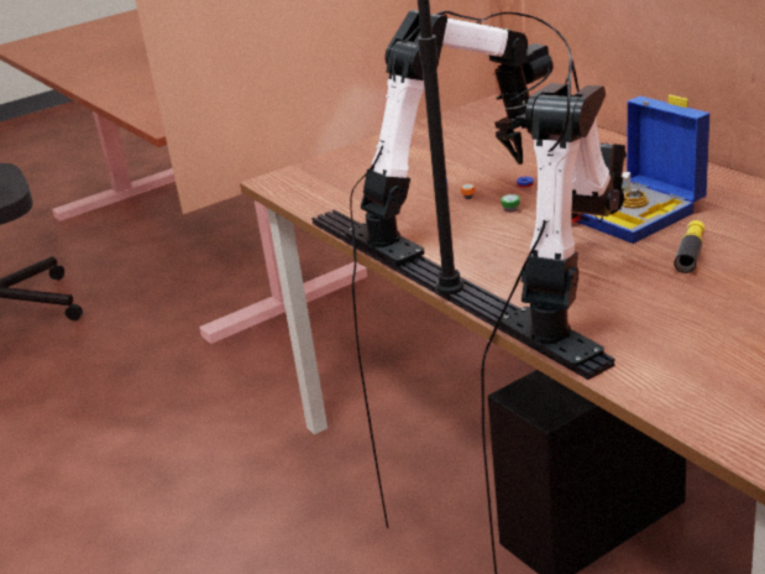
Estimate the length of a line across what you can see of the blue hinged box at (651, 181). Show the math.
Actual span ≈ 31.1 cm
Opposite edges: (624, 239), (688, 104)
Span in the image = √((688 − 624)² + (239 − 104)²) = 149 px
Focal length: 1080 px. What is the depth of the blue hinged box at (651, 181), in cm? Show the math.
Distance = focal length × actual span / span in the image = 1080 × 31.1 / 149 = 225.4 cm
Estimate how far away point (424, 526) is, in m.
2.585
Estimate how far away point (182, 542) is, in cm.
263.9
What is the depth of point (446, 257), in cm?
198.9
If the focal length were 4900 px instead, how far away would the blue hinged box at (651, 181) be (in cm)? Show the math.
Distance = focal length × actual span / span in the image = 4900 × 31.1 / 149 = 1022.8 cm
